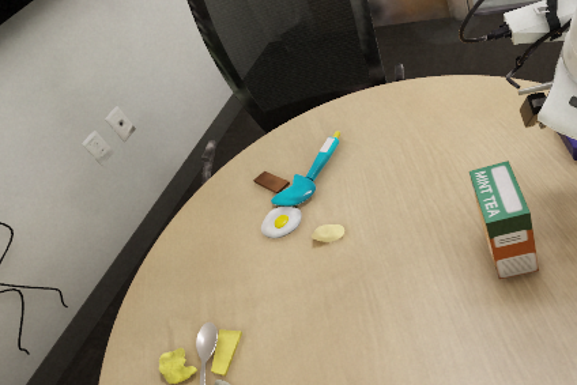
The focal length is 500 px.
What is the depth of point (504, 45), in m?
2.241
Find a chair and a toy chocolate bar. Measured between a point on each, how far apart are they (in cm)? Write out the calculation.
Chair: at (293, 25), depth: about 132.4 cm
Toy chocolate bar: at (276, 187), depth: about 94.2 cm
Offset across the image: about 40.6 cm
Depth offset = 132.4 - 94.2 = 38.2 cm
Total distance = sqrt(offset across the image^2 + depth offset^2) = sqrt(40.6^2 + 38.2^2) = 55.7 cm
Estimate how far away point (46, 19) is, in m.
1.715
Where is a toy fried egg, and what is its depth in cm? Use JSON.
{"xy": [275, 222], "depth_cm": 87.1}
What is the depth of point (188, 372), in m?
0.709
